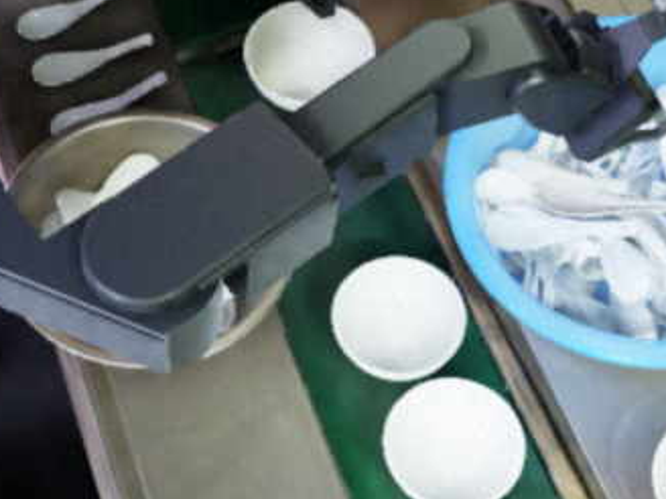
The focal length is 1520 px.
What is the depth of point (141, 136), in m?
1.40
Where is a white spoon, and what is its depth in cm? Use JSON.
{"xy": [520, 224], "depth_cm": 129.6}
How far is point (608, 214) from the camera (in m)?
1.27
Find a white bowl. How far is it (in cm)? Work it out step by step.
Location: (478, 465)
Edge pixels: (383, 440), (523, 440)
Apparent span = 523 − 383 = 140 px
Actual span ≈ 11.6 cm
Depth = focal length × actual span ÷ apparent span = 1520 × 11.6 ÷ 140 = 125.9 cm
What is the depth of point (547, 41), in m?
1.06
